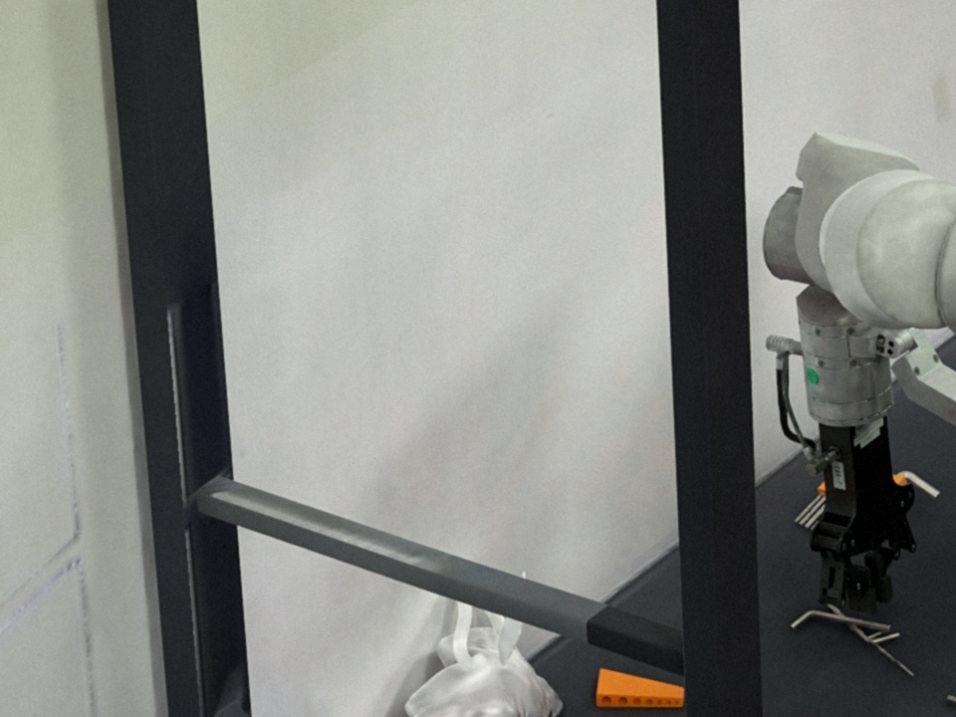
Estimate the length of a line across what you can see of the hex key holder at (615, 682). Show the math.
Physical size: about 5.6 cm
Opposite edges: (597, 688), (682, 688)
Size in the image = 682 - 597 = 85 px
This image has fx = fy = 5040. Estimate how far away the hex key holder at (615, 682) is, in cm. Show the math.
Distance from the camera = focal length * physical size / size in the image = 5040 * 5.6 / 85 = 332.0 cm
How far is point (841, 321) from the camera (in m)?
3.254
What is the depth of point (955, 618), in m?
3.403
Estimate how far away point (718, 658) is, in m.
2.762
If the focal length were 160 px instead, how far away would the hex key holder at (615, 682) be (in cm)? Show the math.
Distance from the camera = focal length * physical size / size in the image = 160 * 5.6 / 85 = 10.5 cm
